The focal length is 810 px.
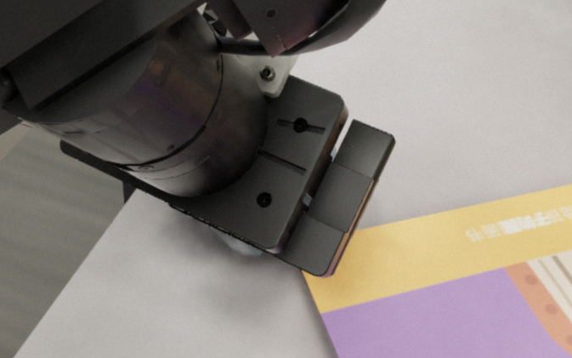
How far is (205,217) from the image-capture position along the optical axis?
0.305m

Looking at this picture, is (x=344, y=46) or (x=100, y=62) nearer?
(x=100, y=62)

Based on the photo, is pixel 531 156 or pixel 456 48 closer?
pixel 531 156

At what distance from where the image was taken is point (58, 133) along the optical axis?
221 millimetres

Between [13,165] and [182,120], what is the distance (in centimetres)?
130.9

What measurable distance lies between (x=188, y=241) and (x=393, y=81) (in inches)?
7.14

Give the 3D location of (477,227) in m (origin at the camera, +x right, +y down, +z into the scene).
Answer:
(0.096, 0.024, 0.402)

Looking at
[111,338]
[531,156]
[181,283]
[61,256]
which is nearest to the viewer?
[111,338]

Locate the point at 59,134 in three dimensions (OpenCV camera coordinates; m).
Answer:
(-0.062, -0.012, 0.222)

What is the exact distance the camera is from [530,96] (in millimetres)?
497

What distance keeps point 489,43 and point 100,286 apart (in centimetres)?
31.1

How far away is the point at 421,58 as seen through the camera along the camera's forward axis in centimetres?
51.7

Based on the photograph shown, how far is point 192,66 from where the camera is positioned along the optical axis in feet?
0.752

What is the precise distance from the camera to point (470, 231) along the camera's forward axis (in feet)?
1.311

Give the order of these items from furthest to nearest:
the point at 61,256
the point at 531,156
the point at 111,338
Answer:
the point at 61,256 → the point at 531,156 → the point at 111,338

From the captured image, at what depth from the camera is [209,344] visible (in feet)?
1.127

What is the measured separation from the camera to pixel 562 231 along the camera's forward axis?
40.5 centimetres

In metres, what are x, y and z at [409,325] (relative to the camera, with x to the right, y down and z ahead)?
(0.054, 0.064, 0.353)

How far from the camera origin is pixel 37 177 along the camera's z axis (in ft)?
4.748

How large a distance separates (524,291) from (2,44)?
0.891 feet

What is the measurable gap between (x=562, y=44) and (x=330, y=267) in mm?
314

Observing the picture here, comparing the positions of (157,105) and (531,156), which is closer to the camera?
(157,105)

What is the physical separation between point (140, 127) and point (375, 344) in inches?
6.51
